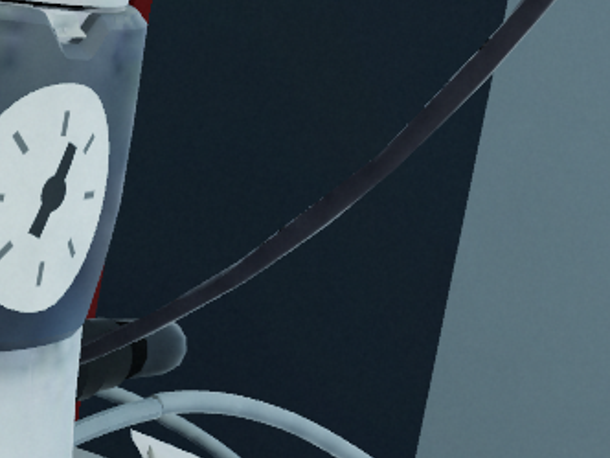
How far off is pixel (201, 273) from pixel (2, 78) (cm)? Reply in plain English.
As the crow flies, pixel (2, 78) to pixel (201, 273) is 78.3 centimeters.

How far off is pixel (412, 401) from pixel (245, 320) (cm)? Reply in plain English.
As the crow flies, pixel (245, 320) to pixel (412, 401) is 24.0 centimeters.

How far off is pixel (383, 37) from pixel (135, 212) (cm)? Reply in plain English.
As the crow flies, pixel (135, 212) to pixel (383, 37) is 23.9 centimeters.

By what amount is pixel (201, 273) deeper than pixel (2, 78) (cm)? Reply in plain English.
The front-to-back separation from pixel (2, 78) back to pixel (201, 273) is 78.2 centimeters.

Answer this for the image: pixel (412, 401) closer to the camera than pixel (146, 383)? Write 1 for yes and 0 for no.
0

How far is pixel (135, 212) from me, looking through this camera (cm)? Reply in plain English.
In camera coordinates, pixel (135, 212) has a depth of 104.6 centimeters.

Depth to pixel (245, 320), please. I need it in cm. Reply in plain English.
In camera coordinates, pixel (245, 320) has a depth of 116.4 centimeters.

